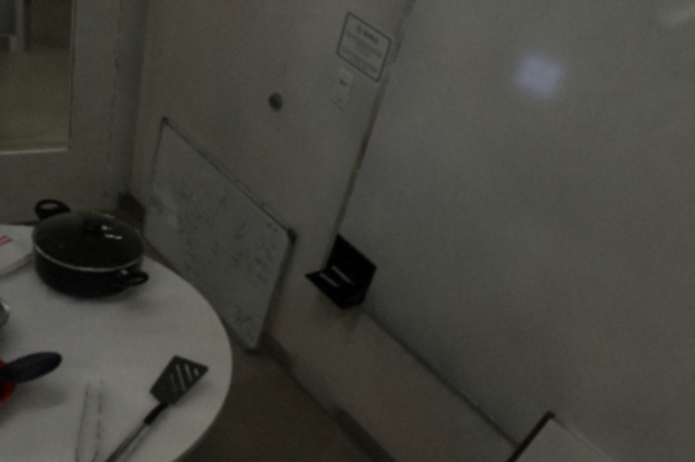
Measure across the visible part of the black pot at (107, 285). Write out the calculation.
True span ≈ 26.5 cm
Opposite edges: (34, 269), (146, 281)
Span in pixels = √((146 - 34)² + (281 - 269)²) = 113 px
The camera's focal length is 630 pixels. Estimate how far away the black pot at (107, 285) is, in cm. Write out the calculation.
Depth = focal length × true span / span in pixels = 630 × 26.5 / 113 = 147.7 cm
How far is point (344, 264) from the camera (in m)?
2.235
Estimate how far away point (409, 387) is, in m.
2.216
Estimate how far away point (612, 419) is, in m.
1.740
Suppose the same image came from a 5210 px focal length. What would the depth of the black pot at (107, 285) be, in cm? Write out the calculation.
Depth = focal length × true span / span in pixels = 5210 × 26.5 / 113 = 1221.8 cm
